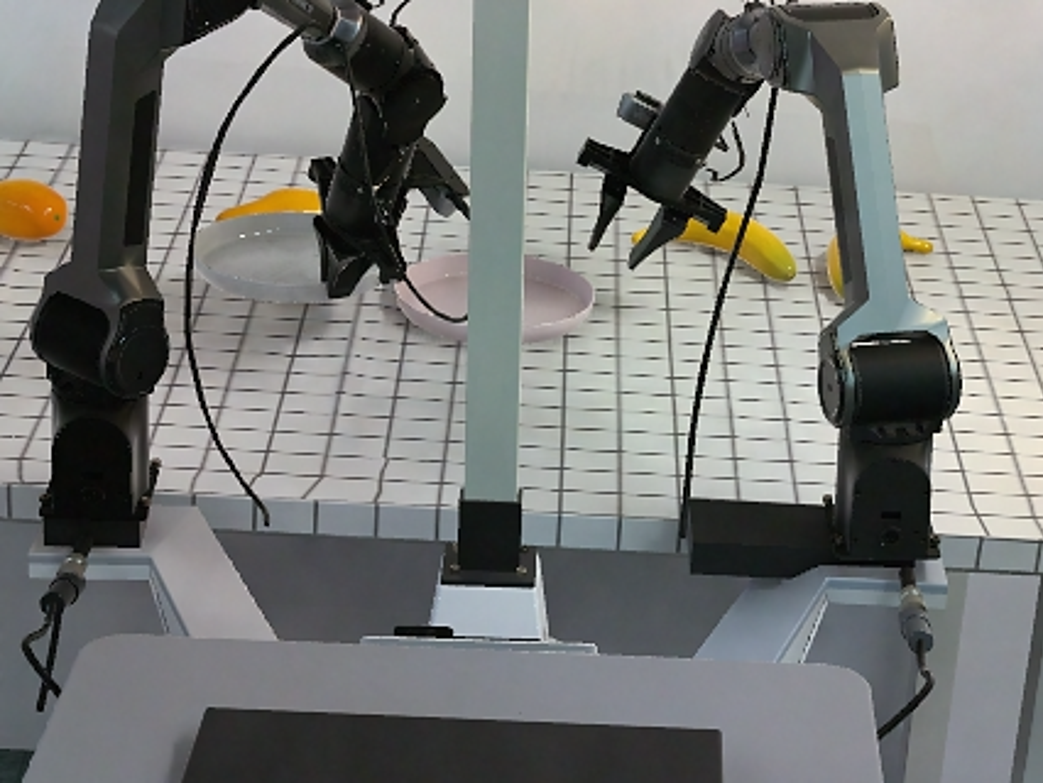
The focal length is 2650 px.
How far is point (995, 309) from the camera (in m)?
2.538
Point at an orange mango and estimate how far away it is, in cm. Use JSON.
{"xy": [28, 216], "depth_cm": 248.4}
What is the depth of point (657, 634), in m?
3.044
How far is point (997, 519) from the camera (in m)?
2.122
